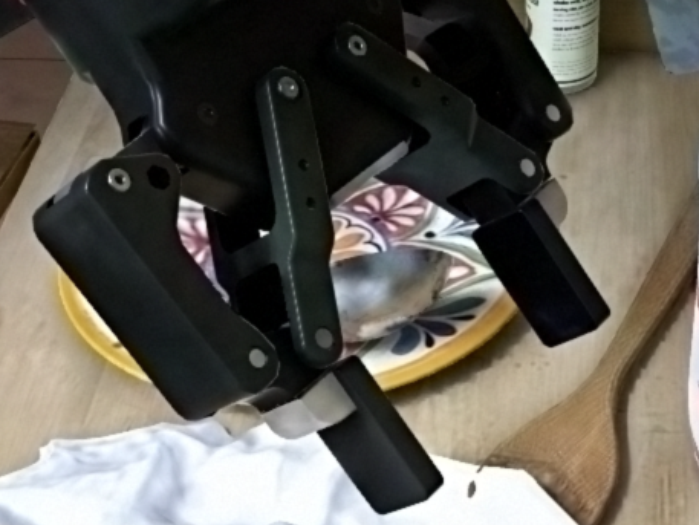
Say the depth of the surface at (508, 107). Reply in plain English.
About 0.480 meters.
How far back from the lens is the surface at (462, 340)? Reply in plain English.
Roughly 0.936 meters from the viewpoint.
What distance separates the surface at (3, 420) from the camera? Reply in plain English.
It's about 0.938 meters away.
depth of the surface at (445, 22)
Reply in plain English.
0.463 meters.
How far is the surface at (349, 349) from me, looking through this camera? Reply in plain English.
About 0.945 meters.
